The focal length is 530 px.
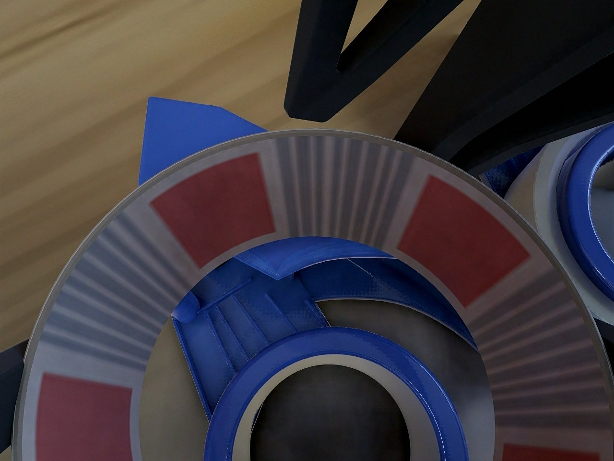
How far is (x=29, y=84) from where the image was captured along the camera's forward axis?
0.232 m

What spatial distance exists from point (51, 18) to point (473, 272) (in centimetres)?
23.3

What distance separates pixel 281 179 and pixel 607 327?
5.6 cm

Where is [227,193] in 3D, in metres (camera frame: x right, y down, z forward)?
(-0.014, -0.007, 0.094)

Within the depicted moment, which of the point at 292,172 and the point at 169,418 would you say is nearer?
the point at 292,172

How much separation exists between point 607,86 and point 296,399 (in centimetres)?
14.3

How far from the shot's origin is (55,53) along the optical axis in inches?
9.35

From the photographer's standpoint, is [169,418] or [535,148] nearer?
[169,418]

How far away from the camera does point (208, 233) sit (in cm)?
10.5

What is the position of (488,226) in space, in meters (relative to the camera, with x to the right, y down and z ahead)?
(0.029, -0.001, 0.083)

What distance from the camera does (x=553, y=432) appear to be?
0.270 ft

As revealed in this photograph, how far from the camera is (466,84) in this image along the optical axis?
0.268ft

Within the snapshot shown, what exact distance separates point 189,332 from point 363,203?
0.116 metres

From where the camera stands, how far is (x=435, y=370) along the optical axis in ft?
0.652

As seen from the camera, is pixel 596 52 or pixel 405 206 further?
pixel 405 206

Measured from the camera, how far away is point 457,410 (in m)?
0.194

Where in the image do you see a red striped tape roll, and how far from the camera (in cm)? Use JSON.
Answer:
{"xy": [558, 375], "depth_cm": 8.1}

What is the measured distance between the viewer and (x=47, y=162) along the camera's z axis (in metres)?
0.221
